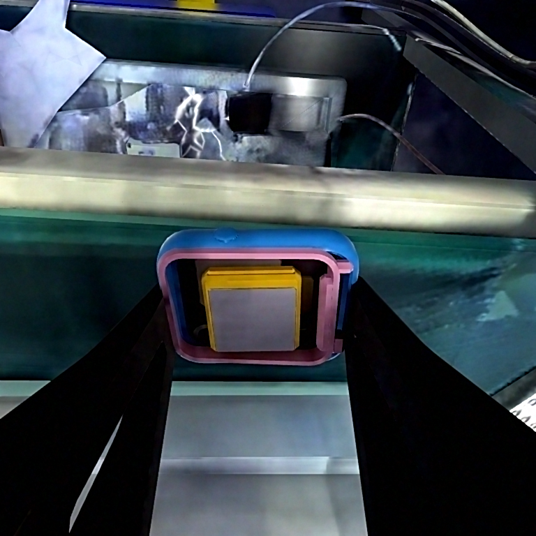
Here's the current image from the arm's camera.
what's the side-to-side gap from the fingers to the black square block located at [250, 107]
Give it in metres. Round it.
left: 0.02
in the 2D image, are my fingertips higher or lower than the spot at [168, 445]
higher
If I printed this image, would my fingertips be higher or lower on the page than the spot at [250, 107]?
lower
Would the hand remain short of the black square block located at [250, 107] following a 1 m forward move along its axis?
no
